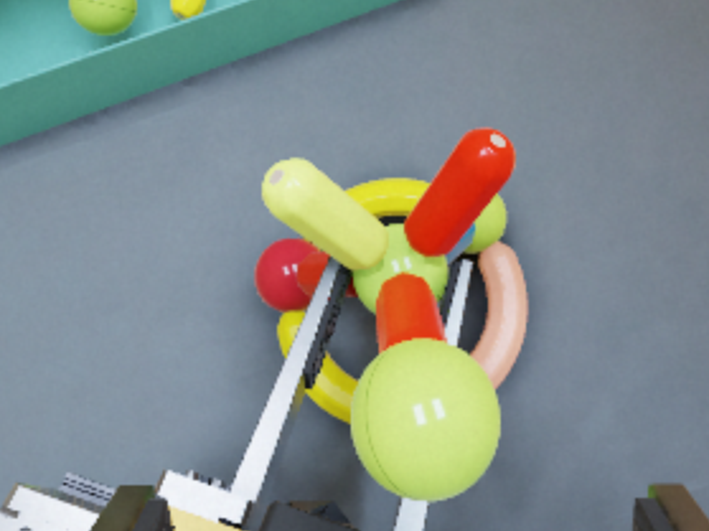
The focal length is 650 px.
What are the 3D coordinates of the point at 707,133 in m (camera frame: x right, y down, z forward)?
(0.189, -0.071, 0.329)

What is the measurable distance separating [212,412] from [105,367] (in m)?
0.056

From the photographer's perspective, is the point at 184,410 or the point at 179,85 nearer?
the point at 184,410

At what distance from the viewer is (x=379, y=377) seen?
5.91 inches

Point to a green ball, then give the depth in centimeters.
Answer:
[425, 423], 14.2 centimeters

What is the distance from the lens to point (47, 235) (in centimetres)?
34.3

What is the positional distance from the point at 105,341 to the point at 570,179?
24.4 centimetres

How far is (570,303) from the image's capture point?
31.9cm

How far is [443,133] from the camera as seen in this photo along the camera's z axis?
1.111 feet

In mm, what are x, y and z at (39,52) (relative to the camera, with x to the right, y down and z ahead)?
(-177, -122, 360)

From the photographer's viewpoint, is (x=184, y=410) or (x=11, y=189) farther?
(x=11, y=189)

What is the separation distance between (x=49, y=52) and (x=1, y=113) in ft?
0.186

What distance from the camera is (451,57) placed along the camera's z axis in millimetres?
346

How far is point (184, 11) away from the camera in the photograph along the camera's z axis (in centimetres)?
34.4

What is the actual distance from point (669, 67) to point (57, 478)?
0.366m

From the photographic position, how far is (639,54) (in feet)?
1.113

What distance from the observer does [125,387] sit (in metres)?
0.327
